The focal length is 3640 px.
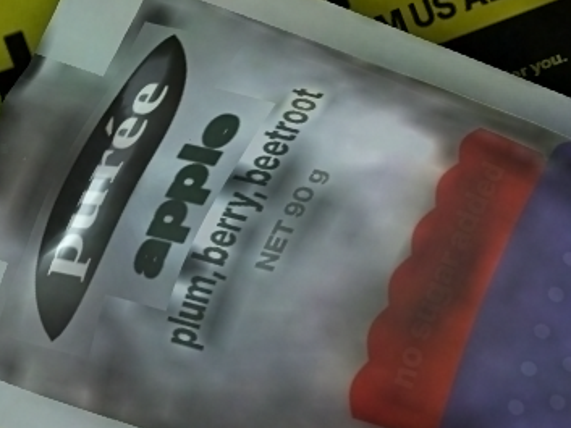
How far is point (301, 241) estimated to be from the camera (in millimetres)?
527

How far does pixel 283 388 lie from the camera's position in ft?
1.711

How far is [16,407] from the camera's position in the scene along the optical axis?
532 millimetres

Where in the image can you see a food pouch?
(157, 265)

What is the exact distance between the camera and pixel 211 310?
527 millimetres

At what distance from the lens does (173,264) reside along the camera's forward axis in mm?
530

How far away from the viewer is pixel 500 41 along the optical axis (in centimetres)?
56.2

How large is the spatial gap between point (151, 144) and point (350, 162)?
0.100 ft

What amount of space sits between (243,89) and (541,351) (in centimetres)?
6.2

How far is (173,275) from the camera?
0.529m

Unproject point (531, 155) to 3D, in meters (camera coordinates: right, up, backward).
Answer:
(0.036, 0.008, -0.529)

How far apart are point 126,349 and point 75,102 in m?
0.041

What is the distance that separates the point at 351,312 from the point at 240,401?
0.021m

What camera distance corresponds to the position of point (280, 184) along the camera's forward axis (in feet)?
1.744

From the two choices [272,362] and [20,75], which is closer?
[272,362]

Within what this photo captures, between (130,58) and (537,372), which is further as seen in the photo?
(130,58)

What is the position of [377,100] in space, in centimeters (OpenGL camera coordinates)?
(1.4, 1.7, -53.7)
